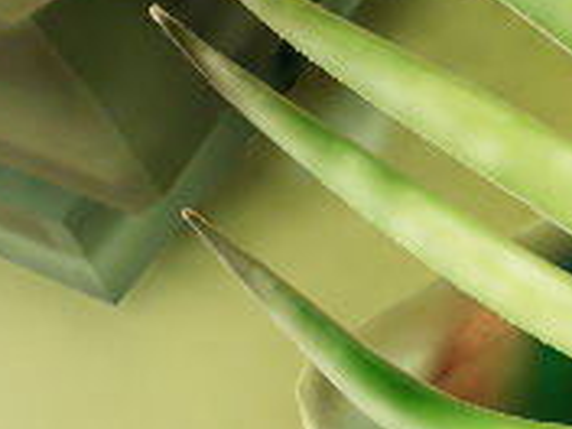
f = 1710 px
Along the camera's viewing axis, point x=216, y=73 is 4.9 inches out.
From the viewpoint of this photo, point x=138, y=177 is 7.9 inches away.
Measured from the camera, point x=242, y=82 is 4.9 inches away.
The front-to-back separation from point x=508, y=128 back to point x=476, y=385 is 1.4 inches.
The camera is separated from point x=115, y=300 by 9.4 inches.
